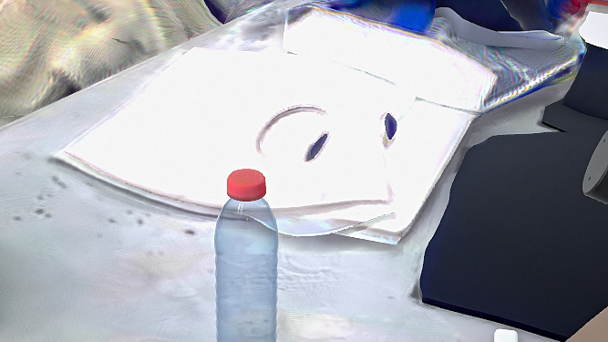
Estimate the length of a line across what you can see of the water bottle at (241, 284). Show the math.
Physical span ~ 6.5 cm
Opposite edges: (215, 284), (277, 284)
Apparent span = 277 - 215 = 62 px
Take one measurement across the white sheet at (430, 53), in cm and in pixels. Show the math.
Physical span ~ 49.8 cm
Opposite edges: (285, 22), (565, 82)
Apparent span = sqrt((565 - 285)**2 + (82 - 22)**2) = 286 px
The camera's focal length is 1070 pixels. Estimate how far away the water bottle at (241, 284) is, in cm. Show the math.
Depth = focal length * physical span / apparent span = 1070 * 6.5 / 62 = 112.2 cm
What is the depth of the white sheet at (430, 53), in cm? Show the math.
Depth = focal length * physical span / apparent span = 1070 * 49.8 / 286 = 186.3 cm
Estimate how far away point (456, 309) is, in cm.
126.0
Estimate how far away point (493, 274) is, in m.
1.317
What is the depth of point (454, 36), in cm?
178.8
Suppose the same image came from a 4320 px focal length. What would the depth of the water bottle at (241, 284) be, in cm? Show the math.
Depth = focal length * physical span / apparent span = 4320 * 6.5 / 62 = 452.9 cm
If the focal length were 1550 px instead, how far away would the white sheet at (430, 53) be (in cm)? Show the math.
Depth = focal length * physical span / apparent span = 1550 * 49.8 / 286 = 269.9 cm
